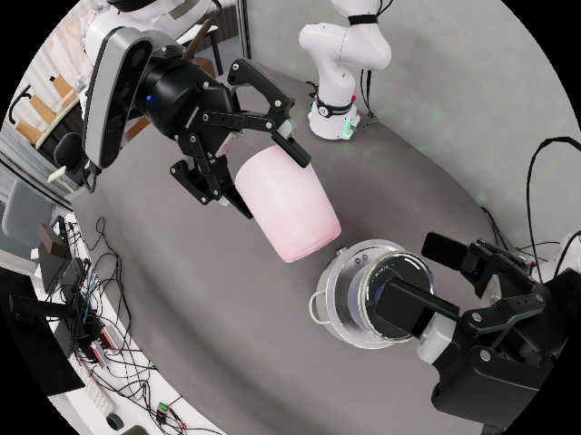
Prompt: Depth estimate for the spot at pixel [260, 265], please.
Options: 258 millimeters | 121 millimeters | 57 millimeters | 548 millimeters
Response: 548 millimeters

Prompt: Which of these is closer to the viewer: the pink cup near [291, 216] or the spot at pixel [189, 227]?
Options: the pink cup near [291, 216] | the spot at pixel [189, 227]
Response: the pink cup near [291, 216]

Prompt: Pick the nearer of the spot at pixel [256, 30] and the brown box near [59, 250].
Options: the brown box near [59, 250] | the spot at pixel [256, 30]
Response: the brown box near [59, 250]

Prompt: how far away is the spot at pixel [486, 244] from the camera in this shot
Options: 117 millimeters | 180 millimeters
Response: 117 millimeters

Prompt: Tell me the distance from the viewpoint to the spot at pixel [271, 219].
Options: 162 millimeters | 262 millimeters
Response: 162 millimeters

